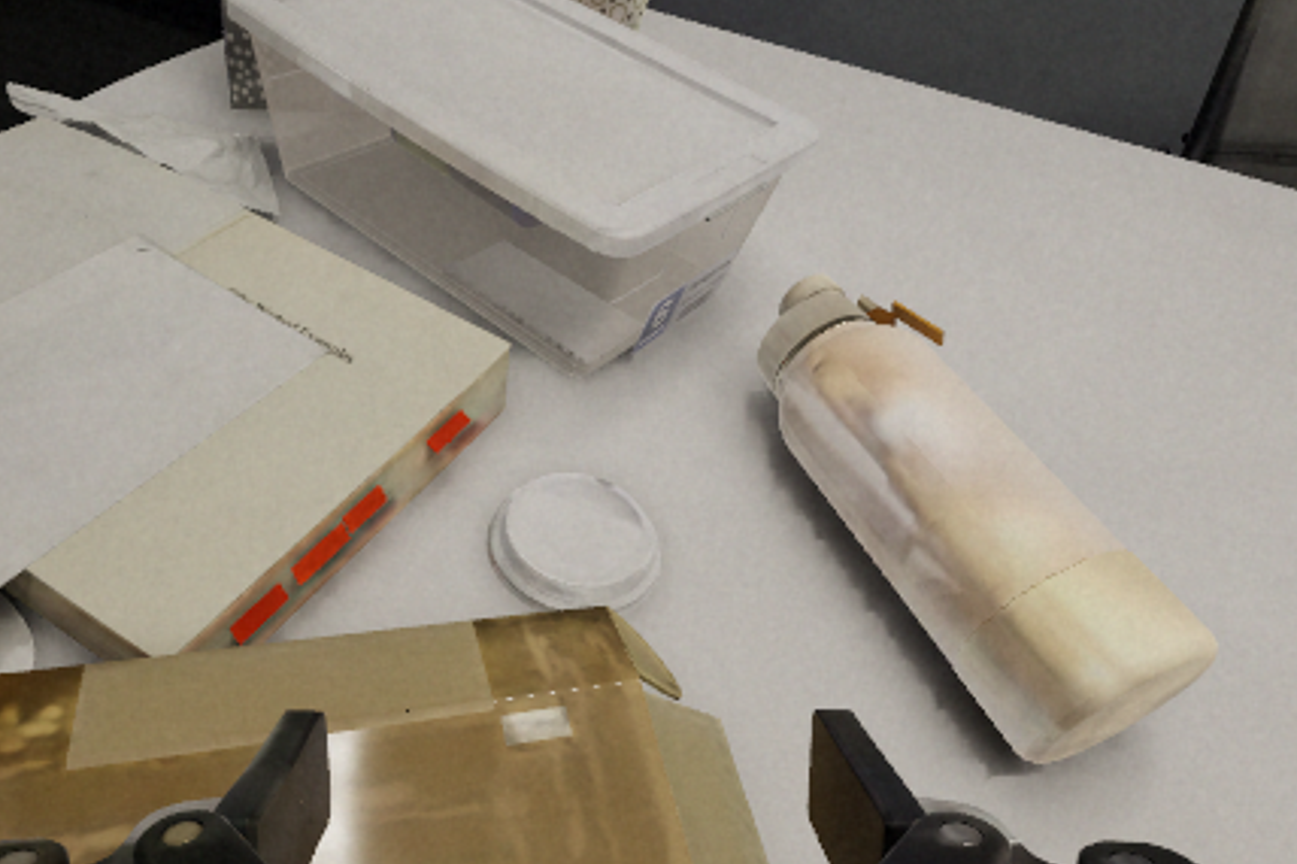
Operator: How far does the white paper sheet @ (31, 447) lie from the point of view of this shot in cm?
Robot: 39.7 centimetres
Operator: Figure out whether the white round lid @ (577, 519) or the cream textbook is nearer the camera.
Robot: the cream textbook
Operator: Measure the straight-line distance from the cream textbook @ (180, 562) to the cream flask @ (919, 450). Measure in cm.
Robot: 32.9 centimetres
